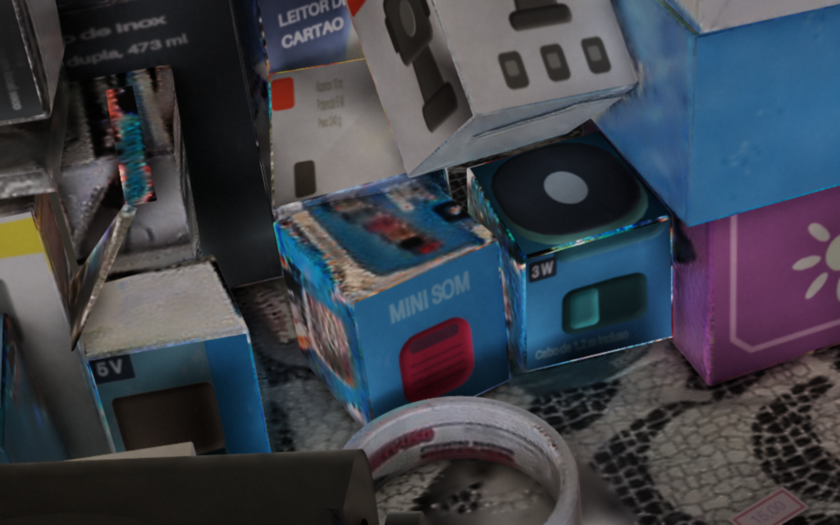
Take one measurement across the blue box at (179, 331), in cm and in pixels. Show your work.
True size ≈ 6.3 cm
Opposite edges: (83, 349), (244, 320)
Size in the image = sqrt((244 - 83)^2 + (349 - 320)^2) = 164 px
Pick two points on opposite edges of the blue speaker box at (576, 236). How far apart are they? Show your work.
True size ≈ 9.8 cm
Opposite edges: (550, 144), (609, 352)
Size in the image = sqrt((609 - 550)^2 + (352 - 144)^2) = 216 px
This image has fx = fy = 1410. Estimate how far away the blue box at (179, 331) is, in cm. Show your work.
Depth = focal length * true size / size in the image = 1410 * 6.3 / 164 = 54.2 cm
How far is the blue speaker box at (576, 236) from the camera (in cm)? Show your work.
Depth = focal length * true size / size in the image = 1410 * 9.8 / 216 = 64.0 cm
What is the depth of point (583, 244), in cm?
58.7
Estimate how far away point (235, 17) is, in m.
0.69
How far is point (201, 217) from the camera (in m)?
0.69
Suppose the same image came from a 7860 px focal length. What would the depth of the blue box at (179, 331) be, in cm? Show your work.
Depth = focal length * true size / size in the image = 7860 * 6.3 / 164 = 301.9 cm
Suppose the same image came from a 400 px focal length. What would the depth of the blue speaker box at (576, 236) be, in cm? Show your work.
Depth = focal length * true size / size in the image = 400 * 9.8 / 216 = 18.1 cm
